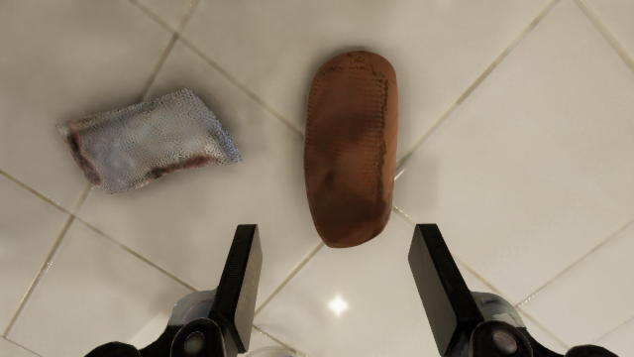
<question>left/right distance from the fingertips to point [286, 275]
[A] left by 2.5 cm
[B] right by 2.5 cm</question>
<answer>[A]</answer>
<question>Where does point [33, 129] sit, left or right, with respect to the gripper?
[A] left
[B] right</question>
<answer>[A]</answer>
<question>Moving forward 3 cm along where it's aimed, does the hand stay short of point [33, 129]?
[A] Yes
[B] No</question>
<answer>[A]</answer>
<question>If I wanted my jaws lined up with point [13, 296], how far would I slide sideways?
[A] right by 18.9 cm
[B] left by 18.9 cm</question>
<answer>[B]</answer>
